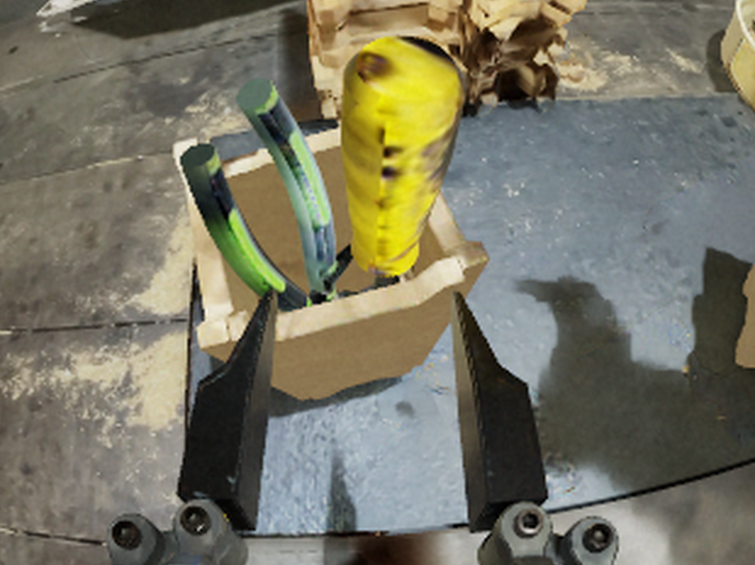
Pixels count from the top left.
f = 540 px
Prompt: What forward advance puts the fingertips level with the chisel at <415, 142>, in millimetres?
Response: approx. 35 mm

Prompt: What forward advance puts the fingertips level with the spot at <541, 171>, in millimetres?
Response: approx. 258 mm

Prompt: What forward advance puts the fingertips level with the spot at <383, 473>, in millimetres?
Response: approx. 41 mm

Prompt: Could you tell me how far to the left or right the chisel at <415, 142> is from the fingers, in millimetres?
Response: right 14 mm

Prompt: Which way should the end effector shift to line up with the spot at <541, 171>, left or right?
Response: right

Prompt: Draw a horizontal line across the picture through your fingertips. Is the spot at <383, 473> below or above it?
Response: below

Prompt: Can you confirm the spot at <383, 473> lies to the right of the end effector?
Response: yes

